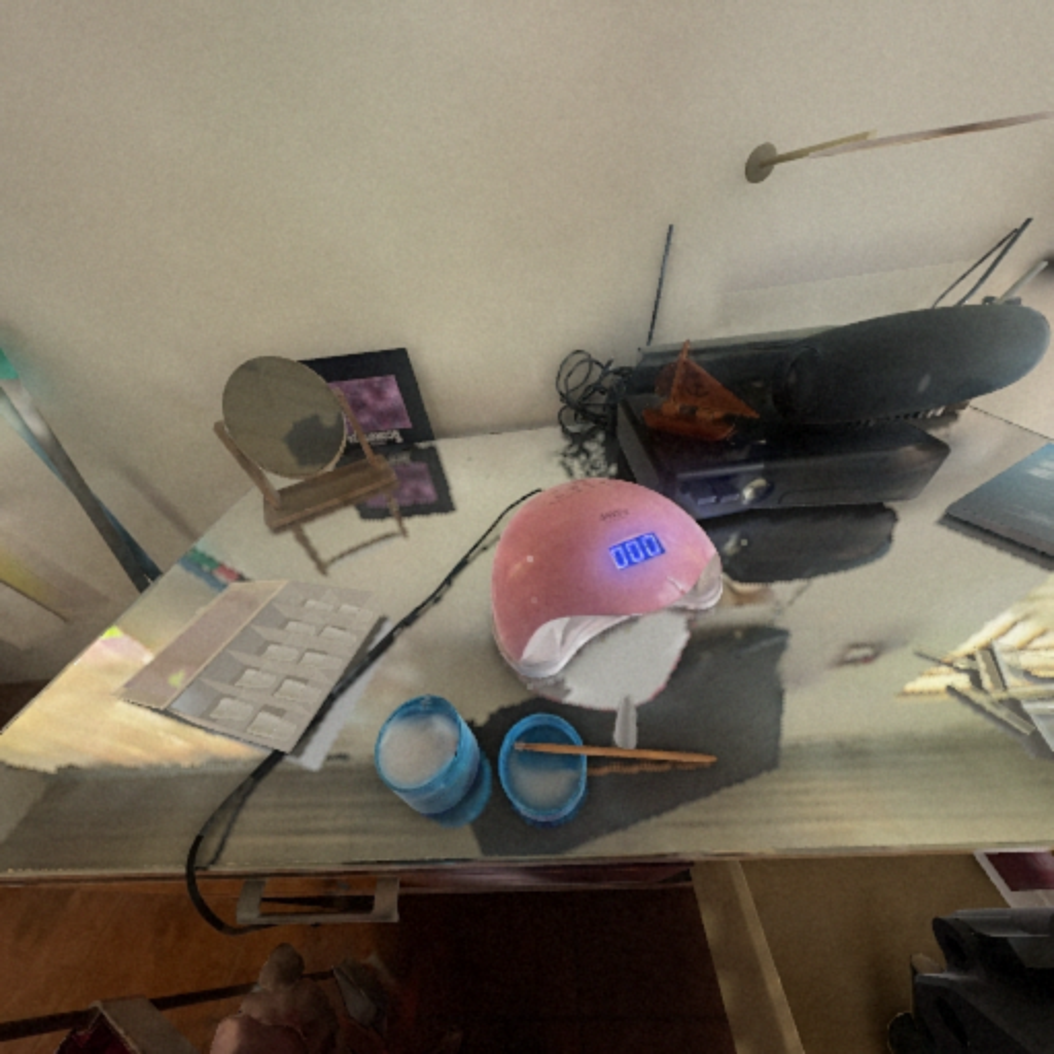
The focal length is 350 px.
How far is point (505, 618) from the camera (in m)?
0.290
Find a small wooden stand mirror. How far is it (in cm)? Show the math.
Location: (305, 416)
Endpoints: (241, 465), (348, 405)
Apparent size = √((348 − 241)² + (465 − 405)²) = 123 px
Real size ≈ 16.0 cm
Depth = focal length × real size / apparent size = 350 × 16.0 / 123 = 45.5 cm
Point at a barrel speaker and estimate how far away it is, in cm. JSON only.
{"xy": [828, 383], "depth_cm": 33.1}
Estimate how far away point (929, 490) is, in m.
0.409
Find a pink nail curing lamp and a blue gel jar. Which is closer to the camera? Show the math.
Pink nail curing lamp: pixel (552, 567), depth ≈ 26.3 cm
Blue gel jar: pixel (418, 758), depth ≈ 21.3 cm
Comparison: 21.3 < 26.3
Closer: blue gel jar
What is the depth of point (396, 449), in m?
0.639
